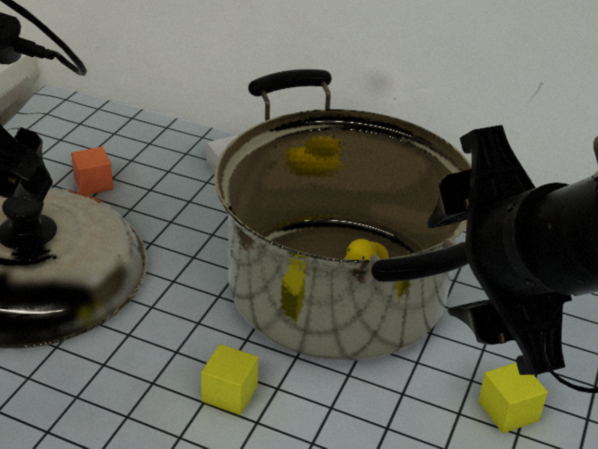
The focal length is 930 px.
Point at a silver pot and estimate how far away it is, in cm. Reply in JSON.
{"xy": [333, 184], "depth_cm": 90.4}
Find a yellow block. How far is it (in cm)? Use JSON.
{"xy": [505, 384], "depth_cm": 71.6}
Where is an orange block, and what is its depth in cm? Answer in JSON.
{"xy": [89, 174], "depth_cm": 94.6}
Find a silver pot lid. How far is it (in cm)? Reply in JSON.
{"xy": [10, 283], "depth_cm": 78.8}
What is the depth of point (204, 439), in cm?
70.8
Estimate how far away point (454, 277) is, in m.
0.87
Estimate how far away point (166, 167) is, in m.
1.00
